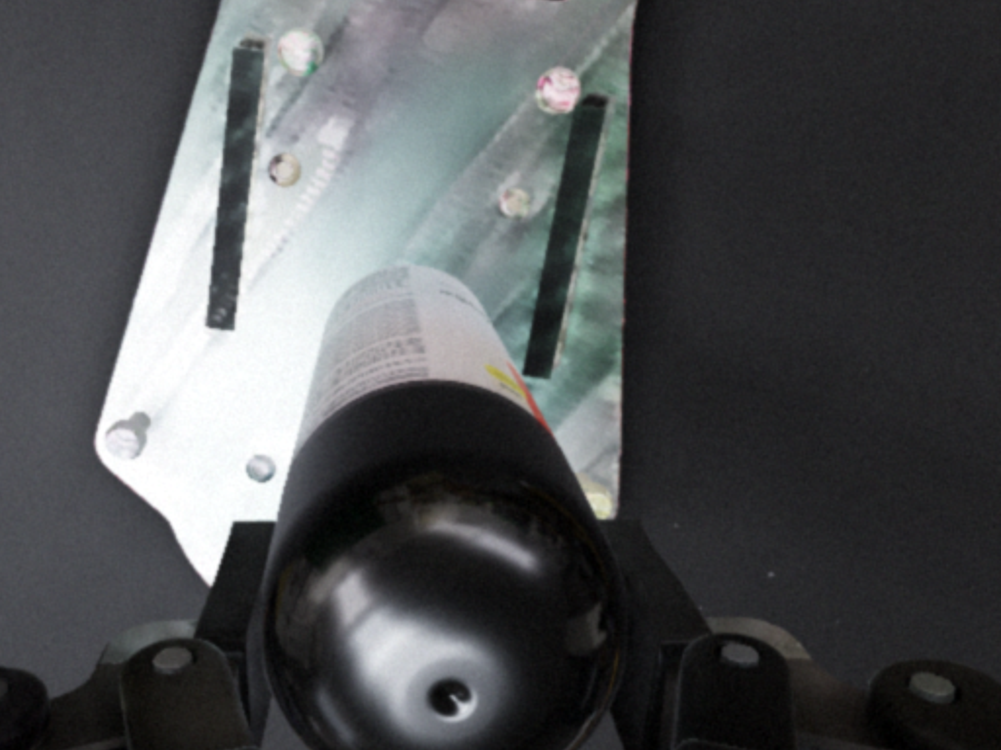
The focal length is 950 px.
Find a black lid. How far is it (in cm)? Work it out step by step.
Pixel: (390, 666)
Endpoints: (261, 592), (625, 592)
Span in pixels = 625 − 261 = 364 px
True span ≈ 4.7 cm
Distance = focal length × true span / span in pixels = 950 × 4.7 / 364 = 12.3 cm
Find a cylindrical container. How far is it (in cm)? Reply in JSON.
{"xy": [438, 319], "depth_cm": 20.9}
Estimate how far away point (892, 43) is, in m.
0.323
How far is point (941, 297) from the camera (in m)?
0.348
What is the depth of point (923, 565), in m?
0.378
